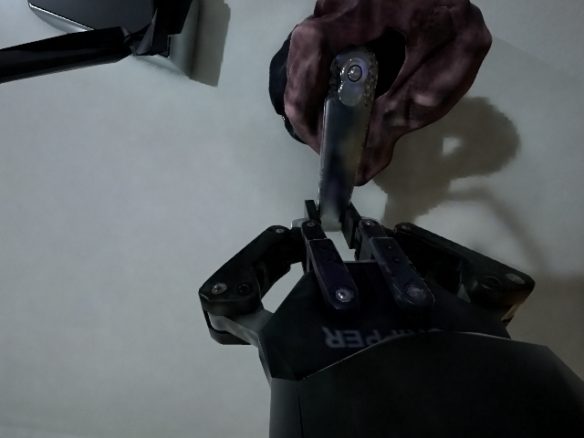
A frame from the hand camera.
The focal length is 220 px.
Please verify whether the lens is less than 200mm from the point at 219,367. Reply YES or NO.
NO
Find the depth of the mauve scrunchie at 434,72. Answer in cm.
around 10.6cm
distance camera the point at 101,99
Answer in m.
around 0.175m
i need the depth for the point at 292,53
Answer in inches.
around 4.4in
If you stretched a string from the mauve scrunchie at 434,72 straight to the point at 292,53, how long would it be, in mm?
around 71mm
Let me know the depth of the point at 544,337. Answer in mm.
around 298mm
